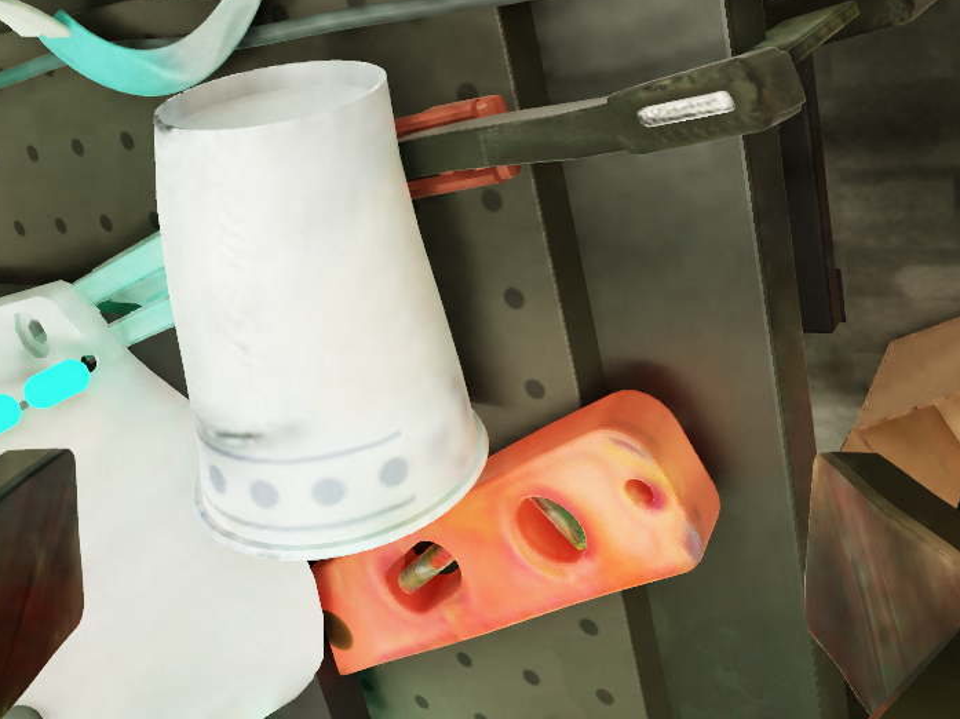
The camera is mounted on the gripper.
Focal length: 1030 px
How wide does the paper cup measure? Tell me briefly. Answer: 2.3 inches wide.
Sanity check: how long is the paper cup really? Tell me briefly. Answer: close to 4.5 inches
